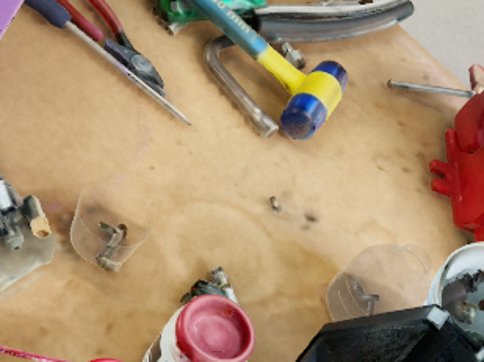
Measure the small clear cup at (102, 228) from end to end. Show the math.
Real span ≈ 5.9 cm
Endpoints: (80, 254), (136, 189)
Span in the image = √((136 − 80)² + (254 − 189)²) = 86 px
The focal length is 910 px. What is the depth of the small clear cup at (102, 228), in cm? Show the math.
Depth = focal length × real span ÷ span in the image = 910 × 5.9 ÷ 86 = 62.4 cm
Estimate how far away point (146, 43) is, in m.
0.753
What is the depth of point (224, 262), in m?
0.667
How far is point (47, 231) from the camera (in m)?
0.582
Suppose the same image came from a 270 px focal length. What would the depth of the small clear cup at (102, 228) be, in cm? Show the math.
Depth = focal length × real span ÷ span in the image = 270 × 5.9 ÷ 86 = 18.5 cm
